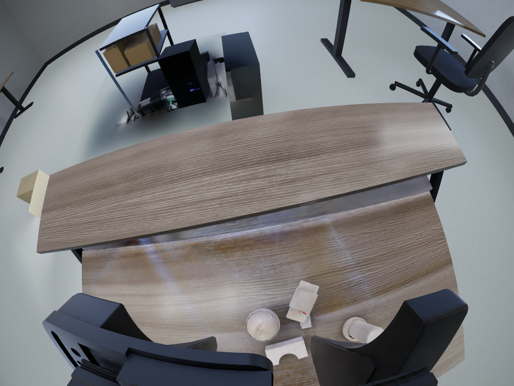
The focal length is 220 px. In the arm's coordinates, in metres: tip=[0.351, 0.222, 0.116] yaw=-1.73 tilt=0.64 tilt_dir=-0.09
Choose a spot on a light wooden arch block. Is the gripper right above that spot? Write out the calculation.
Light wooden arch block: pixel (275, 353)
Going straight down, the gripper lands at: (268, 315)
Offset right in the picture ≈ 0.010 m
Offset up in the picture ≈ -0.067 m
Picture right, in the arm's axes = (cos(yaw), sin(yaw)) = (cos(-1.73), sin(-1.73)) = (-0.159, -0.987)
Picture up, in the arm's axes = (-sin(yaw), cos(yaw)) = (0.987, -0.159)
Move = offset right × picture right + offset up × picture up = 0.010 × (-0.159, -0.987) + (-0.067) × (0.987, -0.159) = (-0.068, 0.001) m
Target = tip + move = (0.351, 0.222) + (-0.068, 0.001) = (0.283, 0.223) m
Length of the move = √((-0.068)² + 0.001²) = 0.068 m
Lined up (within 0.02 m)? 0.068 ≥ 0.02, so no
